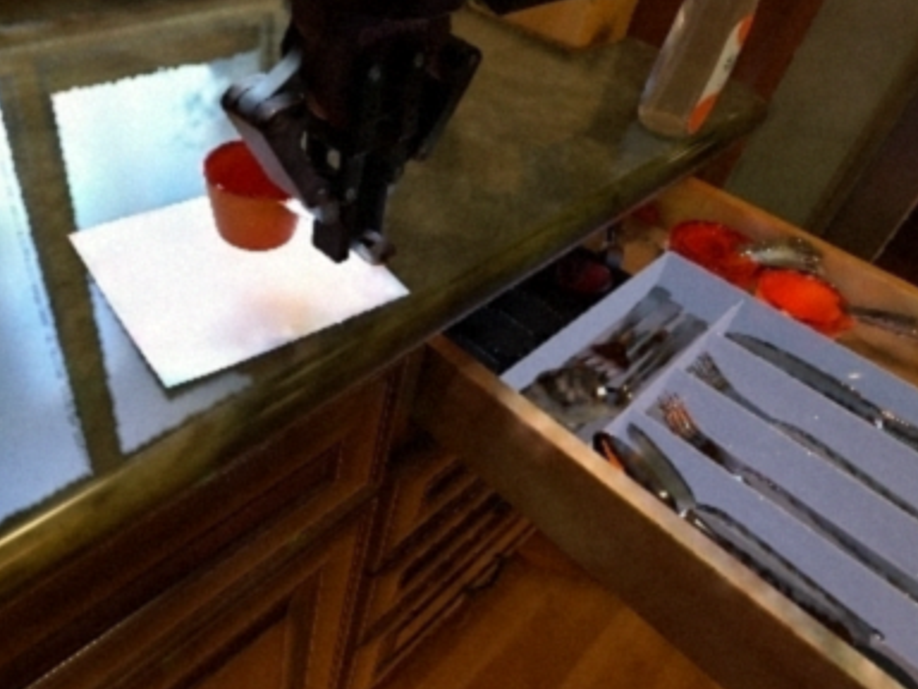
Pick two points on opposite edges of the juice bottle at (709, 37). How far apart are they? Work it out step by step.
Physical span ≈ 5.7 cm
Endpoints: (674, 21), (738, 50)
Span in pixels = sqrt((738 - 674)^2 + (50 - 21)^2) = 70 px
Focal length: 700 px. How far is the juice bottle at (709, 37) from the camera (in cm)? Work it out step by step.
Depth = focal length * physical span / span in pixels = 700 * 5.7 / 70 = 57.0 cm
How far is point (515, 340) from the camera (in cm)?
62.4
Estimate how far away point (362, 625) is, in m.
0.753
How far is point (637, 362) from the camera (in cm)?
61.9
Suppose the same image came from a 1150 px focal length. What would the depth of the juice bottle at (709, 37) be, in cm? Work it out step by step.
Depth = focal length * physical span / span in pixels = 1150 * 5.7 / 70 = 93.6 cm
